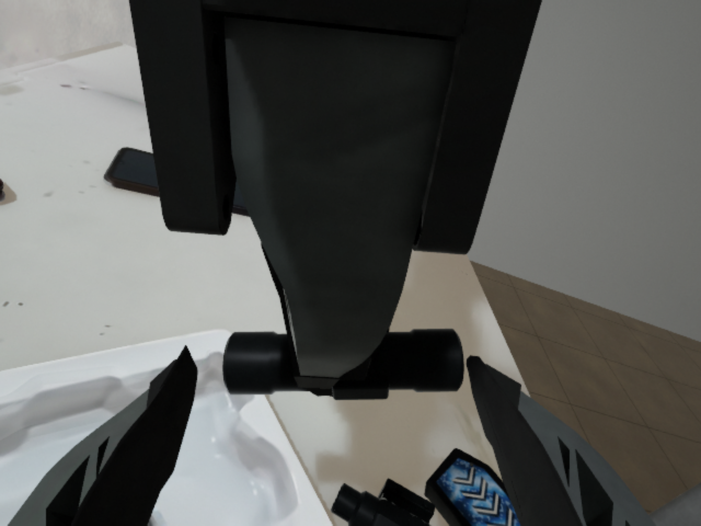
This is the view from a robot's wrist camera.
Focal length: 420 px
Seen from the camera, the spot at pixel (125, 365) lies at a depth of 24.3 centimeters.
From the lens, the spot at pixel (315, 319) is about 7.0 centimeters away.
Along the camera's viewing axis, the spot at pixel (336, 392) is 11.0 centimeters out.
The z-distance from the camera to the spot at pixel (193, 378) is 11.6 centimeters.
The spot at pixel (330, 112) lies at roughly 4.7 centimeters from the camera.
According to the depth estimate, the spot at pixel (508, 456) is 10.0 centimeters from the camera.
